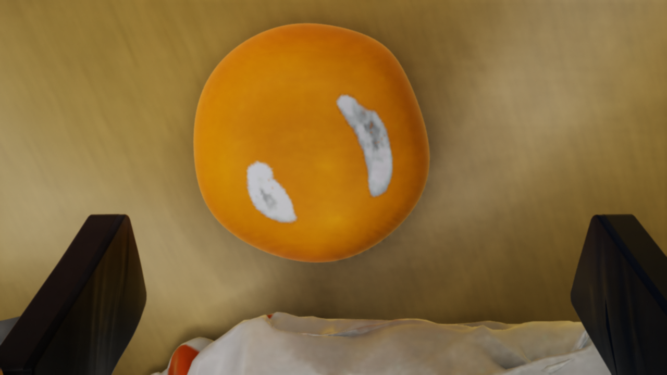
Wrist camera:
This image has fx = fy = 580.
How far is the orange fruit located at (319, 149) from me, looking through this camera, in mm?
163
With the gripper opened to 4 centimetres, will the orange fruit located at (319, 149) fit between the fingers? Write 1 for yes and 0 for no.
0
